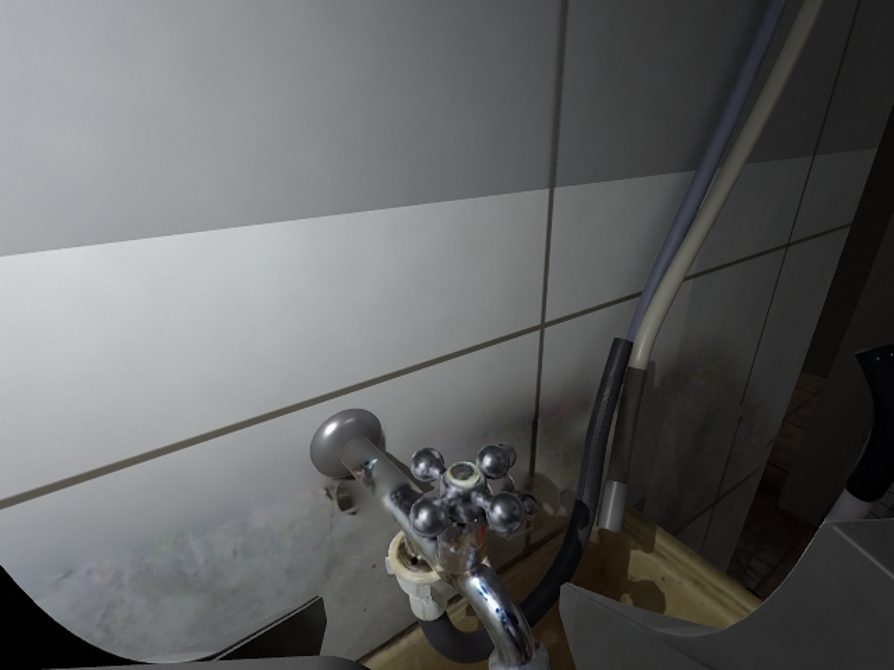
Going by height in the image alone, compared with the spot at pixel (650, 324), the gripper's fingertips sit lower.
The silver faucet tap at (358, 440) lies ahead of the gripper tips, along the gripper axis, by 6 in.
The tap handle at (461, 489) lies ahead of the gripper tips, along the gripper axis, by 2 in.
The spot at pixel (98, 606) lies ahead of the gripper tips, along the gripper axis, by 3 in.
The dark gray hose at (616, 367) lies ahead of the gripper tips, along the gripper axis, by 10 in.
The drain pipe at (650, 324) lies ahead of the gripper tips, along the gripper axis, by 10 in.
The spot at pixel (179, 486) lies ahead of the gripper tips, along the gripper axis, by 4 in.
